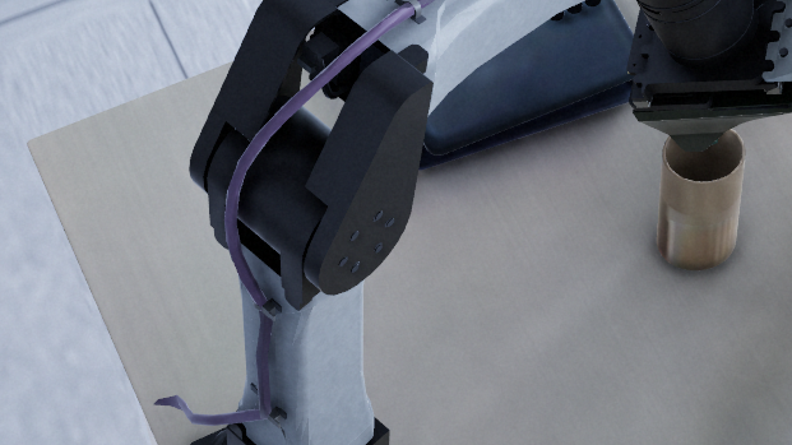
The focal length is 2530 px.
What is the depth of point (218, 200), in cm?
122.0
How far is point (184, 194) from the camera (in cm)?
167.2
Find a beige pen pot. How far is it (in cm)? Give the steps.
Pixel: (686, 207)
Edges: (659, 196), (740, 201)
Apparent span = √((740 − 659)² + (201 − 196)²) = 81 px
Actual span ≈ 5.2 cm
Depth = focal length × actual span ÷ apparent span = 2530 × 5.2 ÷ 81 = 162.4 cm
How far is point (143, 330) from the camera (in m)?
1.611
